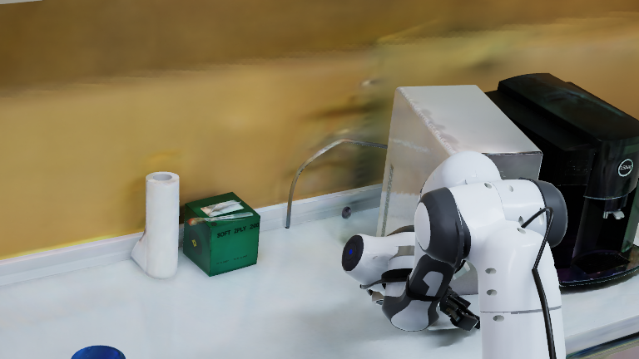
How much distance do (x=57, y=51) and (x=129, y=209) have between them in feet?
1.278

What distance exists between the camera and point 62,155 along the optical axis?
2.253m

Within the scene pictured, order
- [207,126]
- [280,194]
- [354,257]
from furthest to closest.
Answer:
[280,194] > [207,126] > [354,257]

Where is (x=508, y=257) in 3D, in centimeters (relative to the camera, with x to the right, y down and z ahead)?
(25.0, 10.3, 154.9)

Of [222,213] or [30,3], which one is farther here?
[222,213]

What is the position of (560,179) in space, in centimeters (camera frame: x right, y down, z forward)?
(48.5, -0.1, 236.1)

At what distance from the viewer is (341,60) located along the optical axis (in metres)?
2.511

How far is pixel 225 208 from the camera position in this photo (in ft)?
7.806

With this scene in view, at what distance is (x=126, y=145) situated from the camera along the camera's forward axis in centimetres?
231.8

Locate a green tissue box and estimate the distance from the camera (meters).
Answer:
(209,237), 2.336 meters

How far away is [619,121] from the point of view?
2428mm

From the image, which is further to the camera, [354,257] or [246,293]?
[246,293]

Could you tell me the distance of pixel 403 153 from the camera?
2.339 metres

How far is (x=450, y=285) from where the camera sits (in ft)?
7.680

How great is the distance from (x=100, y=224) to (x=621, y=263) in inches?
43.24

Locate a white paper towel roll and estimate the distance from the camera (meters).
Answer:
(161, 254), 2.321 meters

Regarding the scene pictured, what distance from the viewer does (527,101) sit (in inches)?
98.40

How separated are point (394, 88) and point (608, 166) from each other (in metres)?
0.520

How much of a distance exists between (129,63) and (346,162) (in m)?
0.613

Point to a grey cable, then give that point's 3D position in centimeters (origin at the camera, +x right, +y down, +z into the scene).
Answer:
(378,145), at (13.0, -7.5, 256.5)
